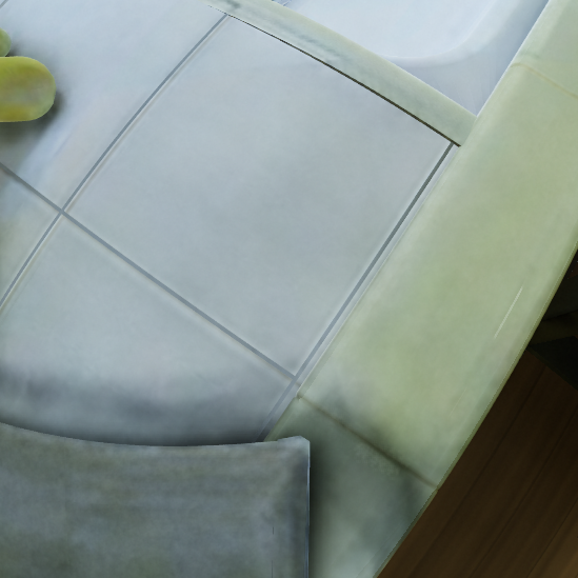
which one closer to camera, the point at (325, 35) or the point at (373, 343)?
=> point at (373, 343)
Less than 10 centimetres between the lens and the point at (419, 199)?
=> nope
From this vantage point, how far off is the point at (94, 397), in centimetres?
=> 17.2
